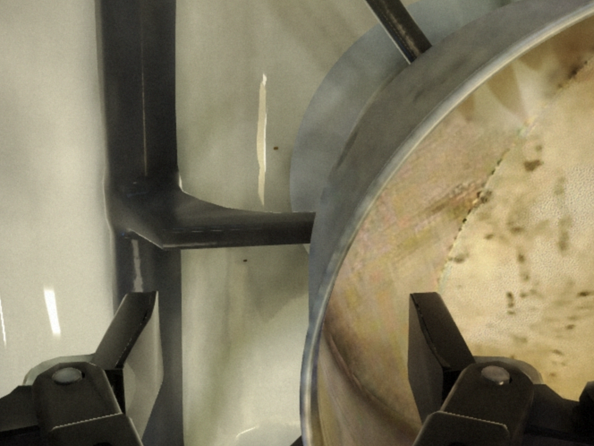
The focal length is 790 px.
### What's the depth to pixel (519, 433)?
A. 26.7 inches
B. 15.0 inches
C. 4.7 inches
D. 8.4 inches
C. 4.7 inches

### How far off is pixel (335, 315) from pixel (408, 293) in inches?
0.8 inches

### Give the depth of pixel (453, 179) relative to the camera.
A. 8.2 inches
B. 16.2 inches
A. 8.2 inches

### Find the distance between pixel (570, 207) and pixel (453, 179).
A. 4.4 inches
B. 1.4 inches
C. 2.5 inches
B. 1.4 inches

